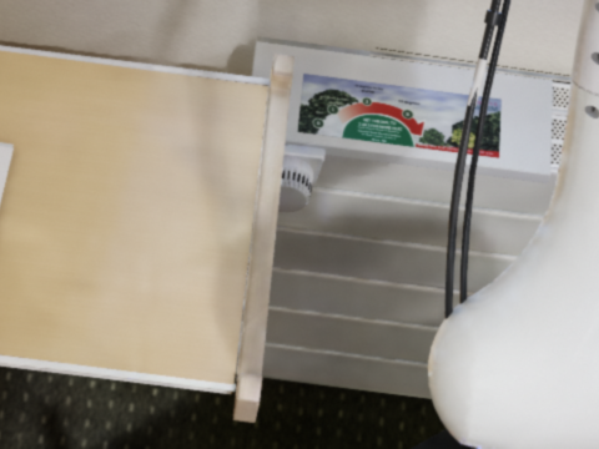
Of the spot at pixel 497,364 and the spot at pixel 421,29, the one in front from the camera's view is the spot at pixel 497,364.
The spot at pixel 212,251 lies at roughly 2.05m from the camera.
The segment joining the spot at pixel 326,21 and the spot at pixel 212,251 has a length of 0.34m.
